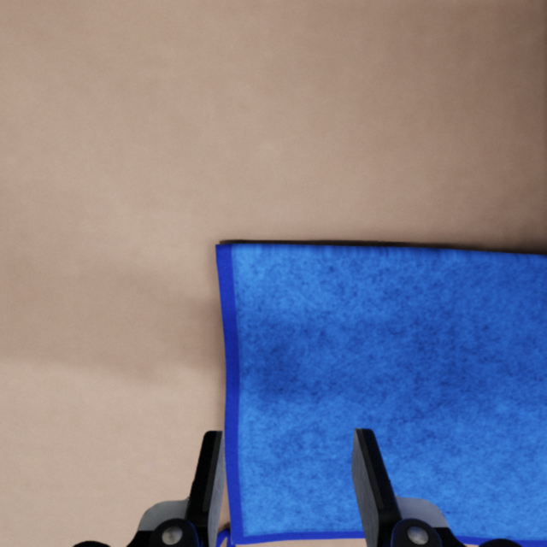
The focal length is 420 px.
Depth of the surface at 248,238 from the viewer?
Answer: 165 millimetres
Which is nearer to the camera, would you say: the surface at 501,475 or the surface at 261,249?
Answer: the surface at 261,249
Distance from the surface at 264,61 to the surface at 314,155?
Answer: 36 millimetres
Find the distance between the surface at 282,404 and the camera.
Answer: 182 millimetres
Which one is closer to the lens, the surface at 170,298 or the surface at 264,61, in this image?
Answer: the surface at 264,61
